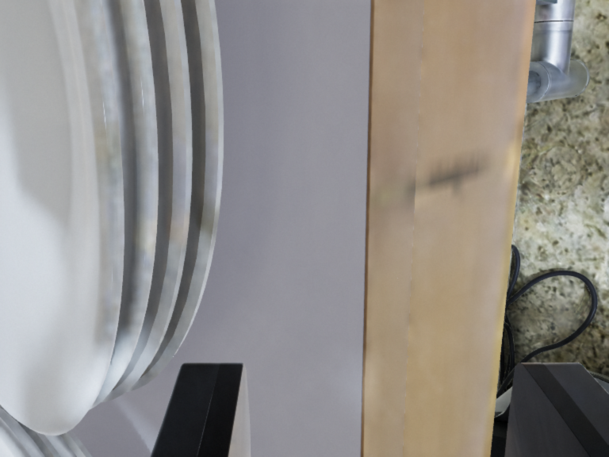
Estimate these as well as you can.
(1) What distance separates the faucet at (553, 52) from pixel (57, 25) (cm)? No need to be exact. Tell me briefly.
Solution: About 62 centimetres.
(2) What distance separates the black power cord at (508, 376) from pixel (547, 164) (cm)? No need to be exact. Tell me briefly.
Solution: About 31 centimetres.
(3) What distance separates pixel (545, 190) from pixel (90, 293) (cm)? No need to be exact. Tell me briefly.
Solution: About 73 centimetres.
